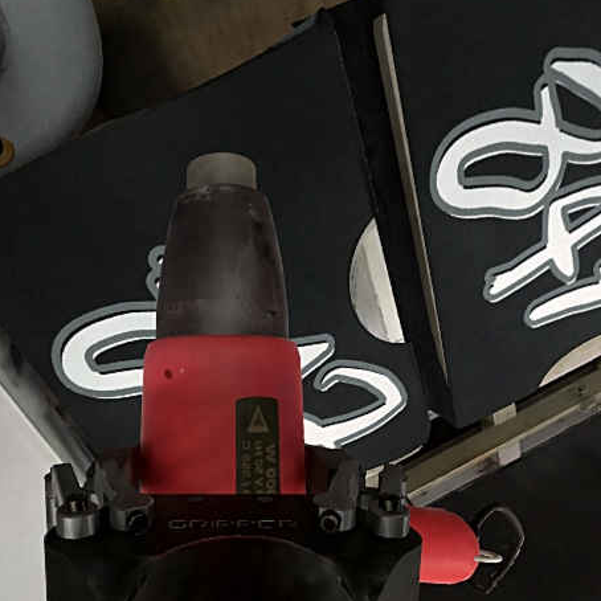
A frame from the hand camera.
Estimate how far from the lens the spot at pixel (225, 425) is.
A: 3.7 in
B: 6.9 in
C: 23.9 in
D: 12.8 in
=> B
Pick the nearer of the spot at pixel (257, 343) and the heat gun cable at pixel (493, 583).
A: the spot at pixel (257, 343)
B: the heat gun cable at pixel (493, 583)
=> A
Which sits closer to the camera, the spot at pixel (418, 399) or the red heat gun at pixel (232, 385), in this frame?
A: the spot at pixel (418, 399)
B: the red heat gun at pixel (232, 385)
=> B
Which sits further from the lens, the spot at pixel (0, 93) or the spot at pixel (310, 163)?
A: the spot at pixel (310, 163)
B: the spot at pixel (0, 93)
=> B
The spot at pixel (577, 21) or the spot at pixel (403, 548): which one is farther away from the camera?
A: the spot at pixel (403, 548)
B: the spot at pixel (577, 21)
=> B
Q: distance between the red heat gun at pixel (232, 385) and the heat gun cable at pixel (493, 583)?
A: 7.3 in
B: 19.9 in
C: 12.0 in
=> C
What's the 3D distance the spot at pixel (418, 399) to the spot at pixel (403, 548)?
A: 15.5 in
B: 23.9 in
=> B
